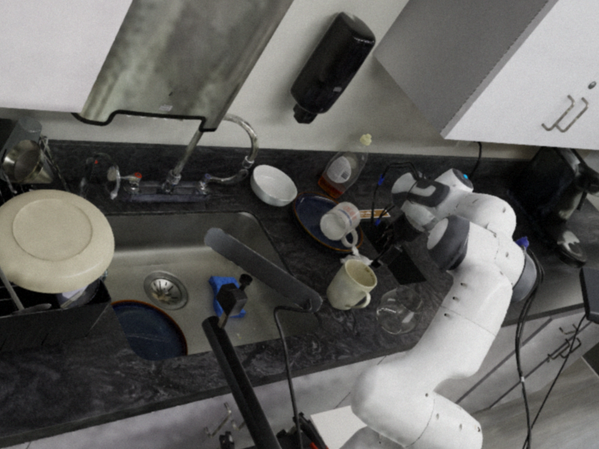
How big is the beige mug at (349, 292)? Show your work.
Actual size ≈ 13.1 cm
Opposite edges: (339, 309), (366, 265)
Apparent size = sqrt((366 - 339)^2 + (309 - 265)^2) = 52 px
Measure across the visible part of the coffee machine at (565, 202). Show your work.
Actual size ≈ 31.2 cm
Opposite edges: (535, 234), (596, 171)
Apparent size = sqrt((596 - 535)^2 + (234 - 171)^2) = 88 px
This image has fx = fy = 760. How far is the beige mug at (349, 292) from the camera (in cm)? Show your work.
Distance = focal length * actual size / apparent size = 760 * 13.1 / 52 = 191.5 cm
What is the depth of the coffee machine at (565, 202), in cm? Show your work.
Distance = focal length * actual size / apparent size = 760 * 31.2 / 88 = 269.5 cm
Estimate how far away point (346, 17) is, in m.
1.790
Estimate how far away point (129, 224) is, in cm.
180.0
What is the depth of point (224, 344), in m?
0.983
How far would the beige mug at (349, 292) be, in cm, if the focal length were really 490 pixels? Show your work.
Distance = focal length * actual size / apparent size = 490 * 13.1 / 52 = 123.4 cm
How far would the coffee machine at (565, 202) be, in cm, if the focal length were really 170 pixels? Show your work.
Distance = focal length * actual size / apparent size = 170 * 31.2 / 88 = 60.3 cm
